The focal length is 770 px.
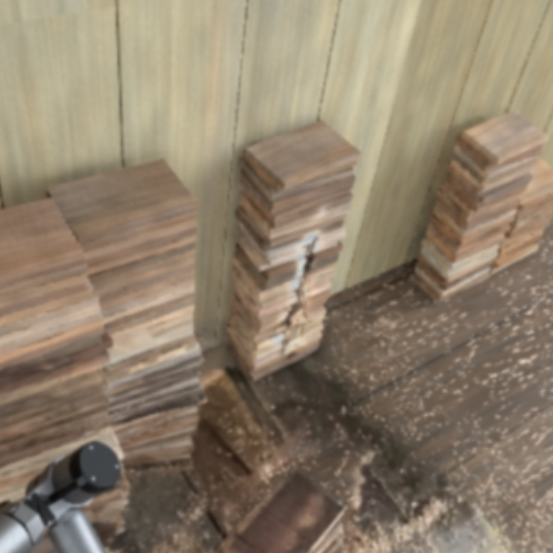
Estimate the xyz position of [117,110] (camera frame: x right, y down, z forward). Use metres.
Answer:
(-0.189, -0.201, 0.995)

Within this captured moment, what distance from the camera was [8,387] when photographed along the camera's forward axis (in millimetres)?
855

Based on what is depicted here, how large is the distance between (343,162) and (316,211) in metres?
0.09

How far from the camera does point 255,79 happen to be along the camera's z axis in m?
1.08

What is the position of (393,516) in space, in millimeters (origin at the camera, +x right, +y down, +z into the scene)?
(198, 404, 1262)

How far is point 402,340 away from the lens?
1535 millimetres

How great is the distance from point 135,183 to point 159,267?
0.359ft

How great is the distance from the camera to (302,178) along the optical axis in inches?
43.73

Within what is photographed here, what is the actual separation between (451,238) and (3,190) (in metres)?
0.85

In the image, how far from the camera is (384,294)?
1.62 metres

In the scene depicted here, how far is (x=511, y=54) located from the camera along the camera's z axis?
4.545 feet

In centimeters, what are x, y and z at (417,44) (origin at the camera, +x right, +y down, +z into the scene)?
(22.5, -36.5, 122.3)

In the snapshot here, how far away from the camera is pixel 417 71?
4.159 ft

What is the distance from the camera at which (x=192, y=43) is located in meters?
0.99

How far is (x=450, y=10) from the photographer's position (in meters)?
1.21
